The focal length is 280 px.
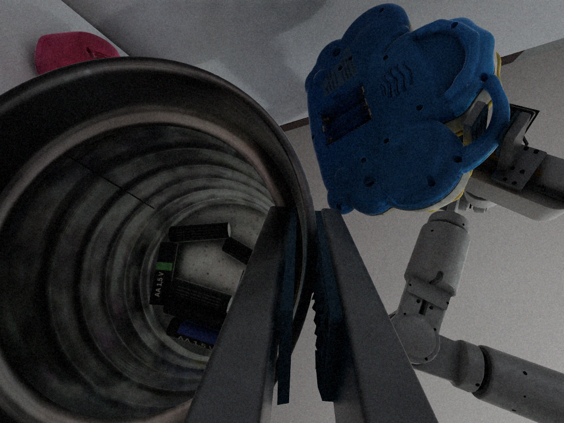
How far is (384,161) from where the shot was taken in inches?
10.15

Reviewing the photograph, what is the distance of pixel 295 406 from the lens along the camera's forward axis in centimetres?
147.4

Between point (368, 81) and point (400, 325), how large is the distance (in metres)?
0.309

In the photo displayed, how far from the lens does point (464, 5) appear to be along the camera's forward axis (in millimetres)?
425

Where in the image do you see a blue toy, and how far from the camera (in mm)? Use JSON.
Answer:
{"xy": [383, 100], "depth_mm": 272}

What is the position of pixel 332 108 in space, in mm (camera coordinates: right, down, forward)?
(58, -119, 323)

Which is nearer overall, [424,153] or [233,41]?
[424,153]

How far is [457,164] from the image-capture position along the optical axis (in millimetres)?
224

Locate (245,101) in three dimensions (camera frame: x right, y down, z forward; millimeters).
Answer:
(-12, -36, 91)

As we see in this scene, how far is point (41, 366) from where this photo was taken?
11.4 cm

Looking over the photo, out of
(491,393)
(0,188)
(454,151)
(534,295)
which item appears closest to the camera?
(0,188)

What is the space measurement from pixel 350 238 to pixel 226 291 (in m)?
0.183

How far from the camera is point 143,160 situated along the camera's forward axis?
6.23 inches

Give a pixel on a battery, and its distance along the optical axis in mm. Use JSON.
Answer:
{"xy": [196, 335], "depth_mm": 209}

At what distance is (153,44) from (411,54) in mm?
316

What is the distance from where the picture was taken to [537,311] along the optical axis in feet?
4.202

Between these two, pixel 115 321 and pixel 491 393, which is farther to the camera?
pixel 491 393

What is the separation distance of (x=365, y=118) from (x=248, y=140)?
22.2cm

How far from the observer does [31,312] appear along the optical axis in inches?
4.88
